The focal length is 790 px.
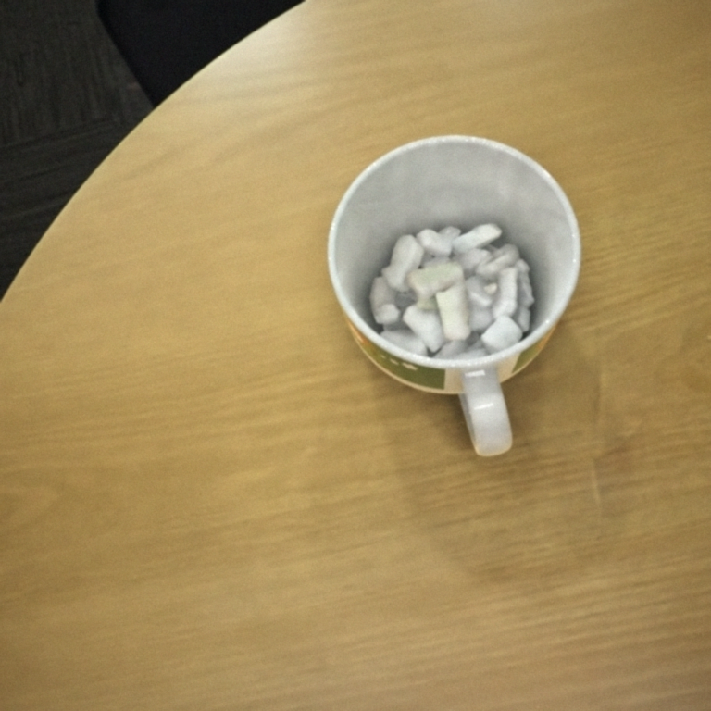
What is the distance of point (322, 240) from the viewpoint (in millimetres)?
481

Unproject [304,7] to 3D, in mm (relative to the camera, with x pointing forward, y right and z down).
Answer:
(531, -34, -233)

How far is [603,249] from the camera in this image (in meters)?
0.46

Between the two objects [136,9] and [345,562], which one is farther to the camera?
[136,9]

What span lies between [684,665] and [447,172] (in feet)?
0.91

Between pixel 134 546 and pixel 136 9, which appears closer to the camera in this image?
pixel 134 546

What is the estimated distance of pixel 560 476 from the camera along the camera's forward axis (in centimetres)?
42.7

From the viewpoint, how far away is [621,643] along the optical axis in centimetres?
40.1

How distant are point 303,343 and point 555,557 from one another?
0.598ft

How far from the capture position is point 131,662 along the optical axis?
42.0cm

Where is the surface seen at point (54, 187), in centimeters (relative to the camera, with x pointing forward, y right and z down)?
(135.7, -51.6, -28.8)

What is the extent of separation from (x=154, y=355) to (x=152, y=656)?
0.17 meters

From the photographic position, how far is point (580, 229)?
46.7cm

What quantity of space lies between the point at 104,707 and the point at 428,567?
185mm

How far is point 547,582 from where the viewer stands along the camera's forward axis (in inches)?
16.24

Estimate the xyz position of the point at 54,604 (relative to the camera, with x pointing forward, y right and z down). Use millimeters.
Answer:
(432, -165, 136)

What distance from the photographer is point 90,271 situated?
48.9 centimetres

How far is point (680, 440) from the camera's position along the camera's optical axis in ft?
1.40

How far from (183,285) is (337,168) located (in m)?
0.12

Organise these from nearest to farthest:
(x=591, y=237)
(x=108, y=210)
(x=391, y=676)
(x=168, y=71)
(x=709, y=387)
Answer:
(x=391, y=676), (x=709, y=387), (x=591, y=237), (x=108, y=210), (x=168, y=71)

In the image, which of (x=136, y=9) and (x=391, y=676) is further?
(x=136, y=9)

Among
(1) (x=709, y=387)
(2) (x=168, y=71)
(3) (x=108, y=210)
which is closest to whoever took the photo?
(1) (x=709, y=387)

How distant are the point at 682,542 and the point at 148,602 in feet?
0.94
